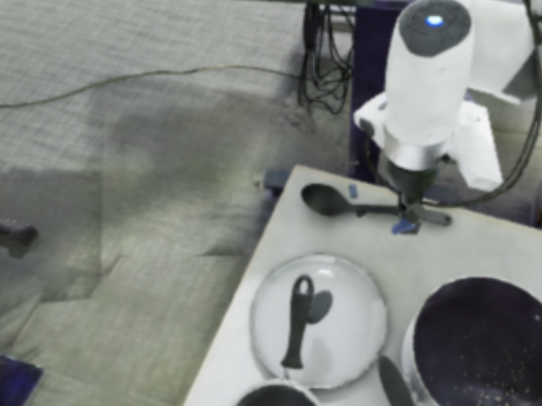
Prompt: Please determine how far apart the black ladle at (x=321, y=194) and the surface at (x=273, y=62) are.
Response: ~1.07 m

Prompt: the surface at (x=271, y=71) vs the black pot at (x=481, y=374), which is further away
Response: the surface at (x=271, y=71)

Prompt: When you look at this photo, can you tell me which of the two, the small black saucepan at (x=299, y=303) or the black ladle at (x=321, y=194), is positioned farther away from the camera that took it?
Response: the black ladle

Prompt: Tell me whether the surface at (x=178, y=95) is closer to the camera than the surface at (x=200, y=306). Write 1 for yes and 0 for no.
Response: 0

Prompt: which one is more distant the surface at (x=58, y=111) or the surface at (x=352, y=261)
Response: the surface at (x=58, y=111)

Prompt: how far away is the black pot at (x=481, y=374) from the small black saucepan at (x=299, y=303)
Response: ~0.32 m

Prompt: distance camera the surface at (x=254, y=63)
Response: ~1.75 m

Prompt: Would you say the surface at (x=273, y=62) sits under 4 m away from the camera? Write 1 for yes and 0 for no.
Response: 1

